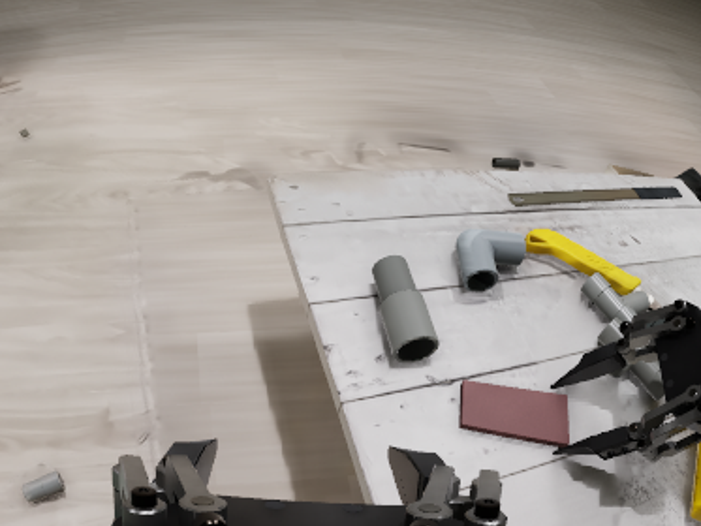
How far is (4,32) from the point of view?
1.104 meters

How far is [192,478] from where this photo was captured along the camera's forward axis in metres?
0.128

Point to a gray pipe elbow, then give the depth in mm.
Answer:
(476, 269), 435 mm

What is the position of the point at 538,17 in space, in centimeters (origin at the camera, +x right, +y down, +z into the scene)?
(56.9, -73.1, 150.8)

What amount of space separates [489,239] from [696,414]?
0.737 feet

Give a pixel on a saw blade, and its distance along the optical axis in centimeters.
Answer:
(639, 194), 58.9 centimeters

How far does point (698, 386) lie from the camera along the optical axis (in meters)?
0.289

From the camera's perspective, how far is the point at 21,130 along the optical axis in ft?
2.780

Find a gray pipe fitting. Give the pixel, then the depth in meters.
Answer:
(393, 277), 0.412 meters

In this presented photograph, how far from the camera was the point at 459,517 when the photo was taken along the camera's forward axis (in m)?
0.158

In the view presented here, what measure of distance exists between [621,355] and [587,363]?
0.026 metres

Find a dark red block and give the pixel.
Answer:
(540, 414)

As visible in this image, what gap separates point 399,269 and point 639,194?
1.166ft

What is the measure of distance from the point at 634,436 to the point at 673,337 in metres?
0.071

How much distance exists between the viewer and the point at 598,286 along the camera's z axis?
45.3 cm

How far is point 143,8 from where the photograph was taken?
3.995 feet

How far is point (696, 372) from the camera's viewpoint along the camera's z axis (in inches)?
11.83

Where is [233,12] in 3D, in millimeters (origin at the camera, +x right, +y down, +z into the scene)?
(-267, -606, 1235)
